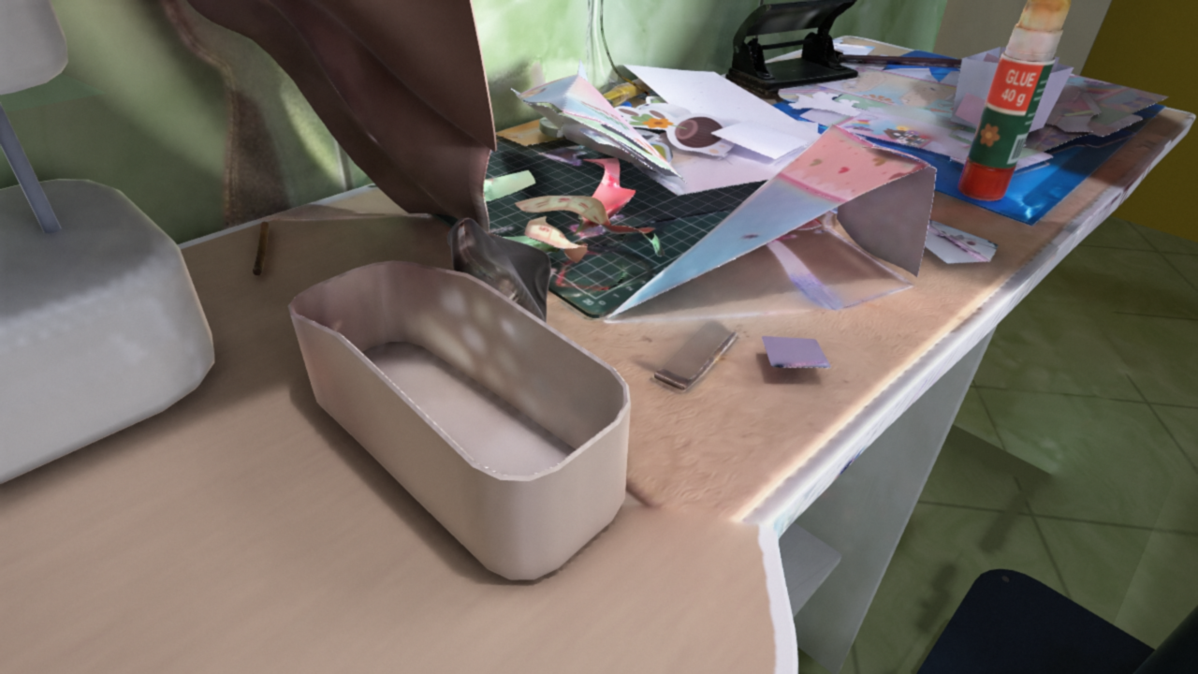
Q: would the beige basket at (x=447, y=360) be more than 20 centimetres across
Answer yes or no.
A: No.
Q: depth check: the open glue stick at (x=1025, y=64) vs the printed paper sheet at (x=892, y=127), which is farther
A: The printed paper sheet.
